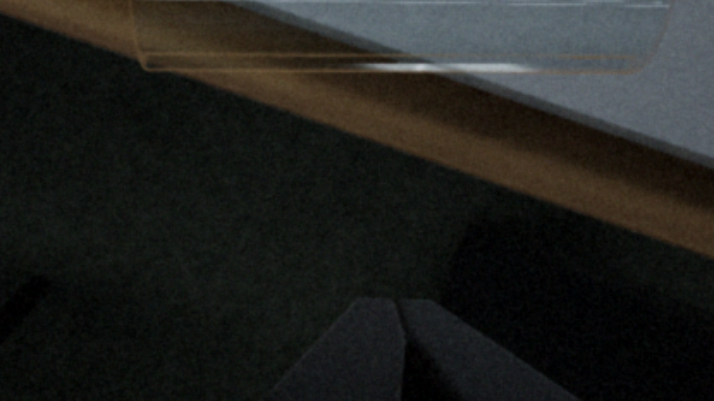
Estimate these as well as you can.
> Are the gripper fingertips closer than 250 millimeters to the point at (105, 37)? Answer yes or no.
Yes.
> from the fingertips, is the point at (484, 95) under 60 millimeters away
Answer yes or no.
No.
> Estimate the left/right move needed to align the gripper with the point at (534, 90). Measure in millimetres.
Right 39 millimeters.
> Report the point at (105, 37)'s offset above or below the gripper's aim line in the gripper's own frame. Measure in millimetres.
Up 11 millimeters.
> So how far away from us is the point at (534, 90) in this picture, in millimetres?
About 209 millimeters.
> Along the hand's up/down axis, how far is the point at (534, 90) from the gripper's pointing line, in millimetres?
Up 4 millimeters.
